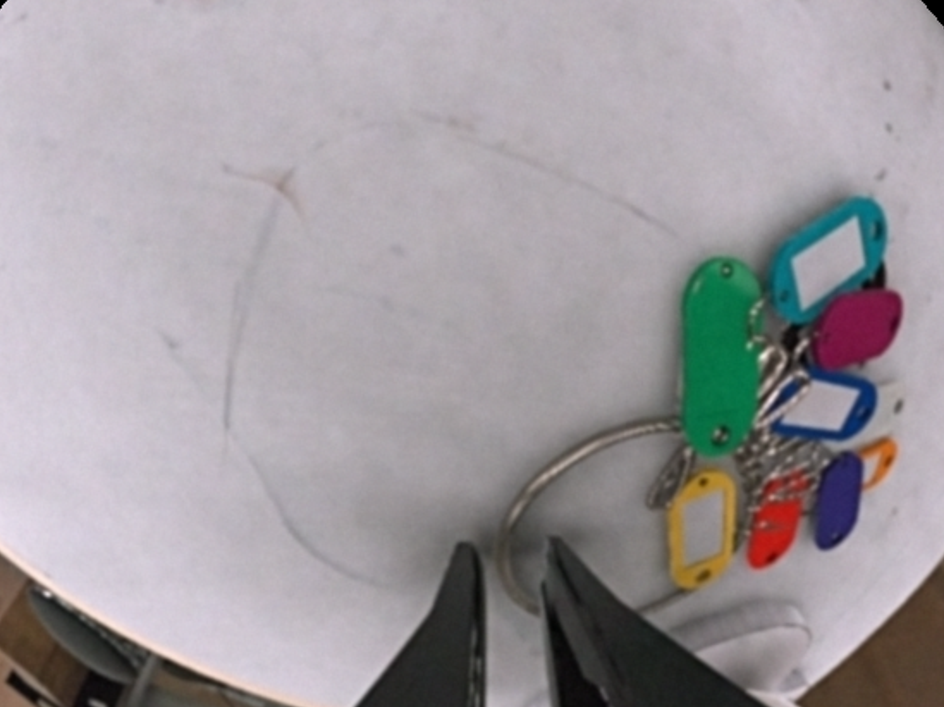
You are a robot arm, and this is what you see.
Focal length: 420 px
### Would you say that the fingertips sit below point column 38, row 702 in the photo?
No

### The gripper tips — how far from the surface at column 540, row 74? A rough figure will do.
11 centimeters

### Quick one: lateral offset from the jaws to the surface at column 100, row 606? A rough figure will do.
Left 21 centimeters

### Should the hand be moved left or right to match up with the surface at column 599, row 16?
Right

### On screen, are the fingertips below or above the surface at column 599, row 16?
Below

